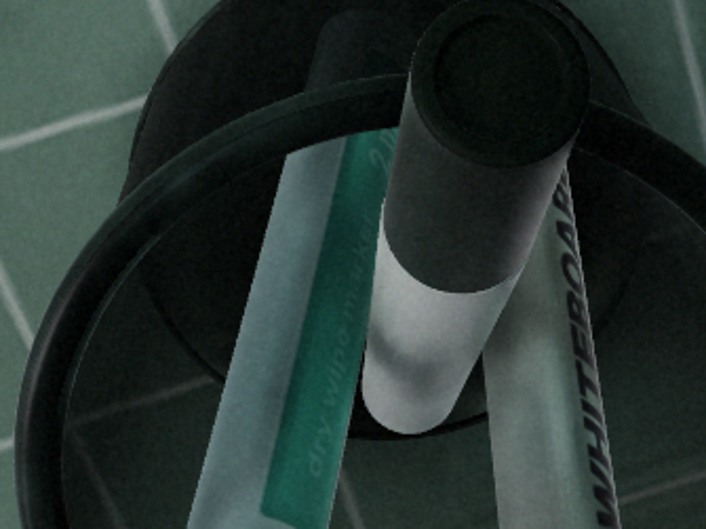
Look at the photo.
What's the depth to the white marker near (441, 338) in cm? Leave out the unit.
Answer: 17.9
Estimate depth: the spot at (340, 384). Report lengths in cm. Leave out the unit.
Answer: 19.5
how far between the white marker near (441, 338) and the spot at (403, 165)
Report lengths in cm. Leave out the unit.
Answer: 4.7
